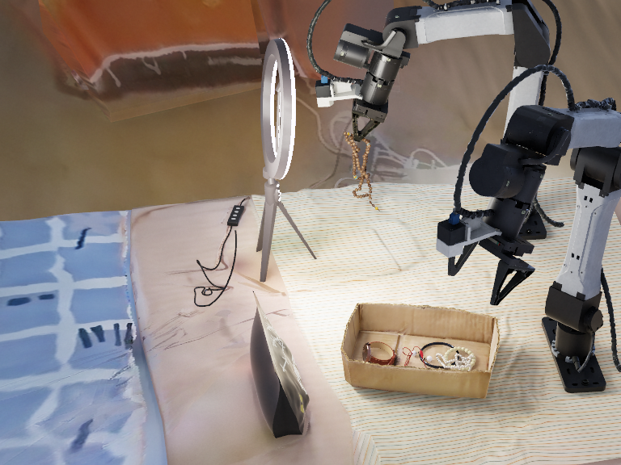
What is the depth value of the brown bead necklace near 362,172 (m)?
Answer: 2.58 m
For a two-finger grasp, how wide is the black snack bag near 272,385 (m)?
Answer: 0.07 m
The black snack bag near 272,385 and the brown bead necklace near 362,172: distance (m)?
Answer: 0.66 m
